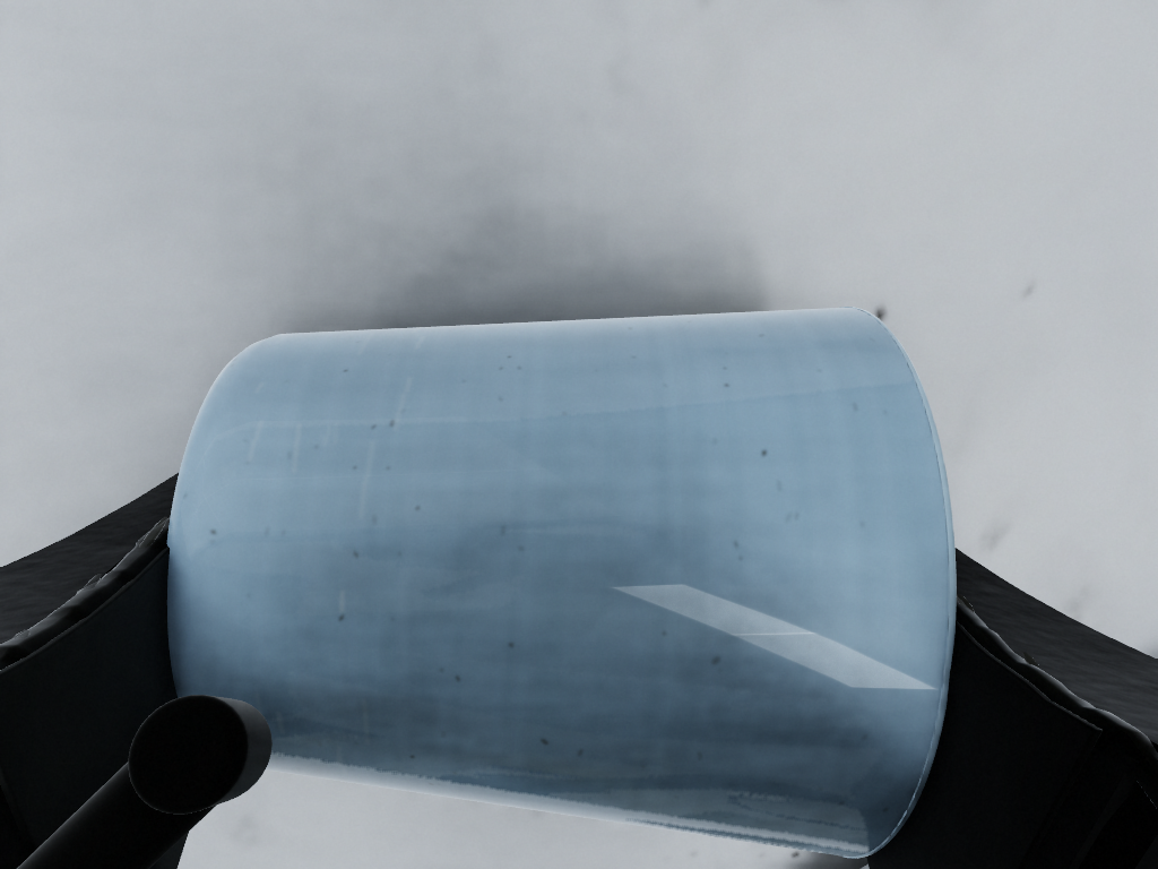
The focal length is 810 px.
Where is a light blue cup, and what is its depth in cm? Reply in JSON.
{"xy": [618, 560], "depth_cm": 8.2}
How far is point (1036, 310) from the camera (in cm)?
16.0
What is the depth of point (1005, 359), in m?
0.16
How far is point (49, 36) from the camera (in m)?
0.12
